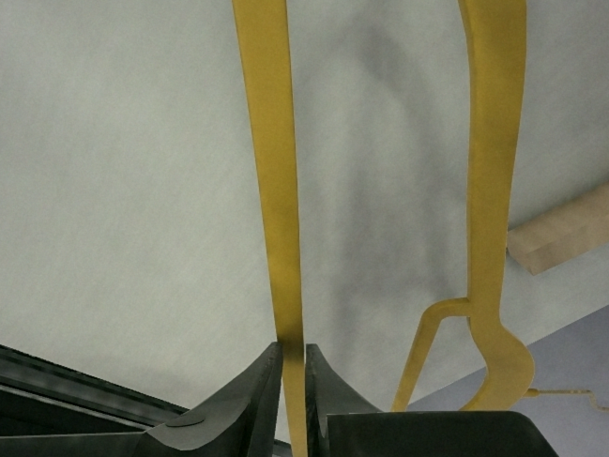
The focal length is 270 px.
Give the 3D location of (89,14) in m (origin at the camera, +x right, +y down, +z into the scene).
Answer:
(-0.079, -0.079, 0.102)

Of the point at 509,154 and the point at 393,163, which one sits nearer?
the point at 509,154

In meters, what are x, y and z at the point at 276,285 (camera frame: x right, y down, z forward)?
(-0.011, 0.023, 0.107)

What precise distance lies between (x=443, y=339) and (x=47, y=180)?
0.875ft

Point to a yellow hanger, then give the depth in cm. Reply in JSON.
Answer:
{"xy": [494, 123], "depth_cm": 7.1}

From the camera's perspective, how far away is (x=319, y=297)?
7.05 inches

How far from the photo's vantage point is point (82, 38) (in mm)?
105

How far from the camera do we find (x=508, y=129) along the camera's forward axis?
72mm

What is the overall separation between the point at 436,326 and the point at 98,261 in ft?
0.607

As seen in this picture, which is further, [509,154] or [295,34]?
[295,34]

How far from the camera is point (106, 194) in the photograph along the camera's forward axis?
0.454 feet

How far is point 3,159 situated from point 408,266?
0.707ft

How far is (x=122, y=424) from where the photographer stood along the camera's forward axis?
0.251 meters

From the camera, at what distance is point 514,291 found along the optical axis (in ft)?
0.593

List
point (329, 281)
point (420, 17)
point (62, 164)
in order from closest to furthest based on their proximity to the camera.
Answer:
point (420, 17)
point (62, 164)
point (329, 281)

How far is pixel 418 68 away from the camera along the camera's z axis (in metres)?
0.112

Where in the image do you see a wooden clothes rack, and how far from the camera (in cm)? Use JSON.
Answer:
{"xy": [582, 213], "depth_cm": 13.6}

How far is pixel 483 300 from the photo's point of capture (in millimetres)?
108

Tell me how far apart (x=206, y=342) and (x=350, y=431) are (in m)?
0.202
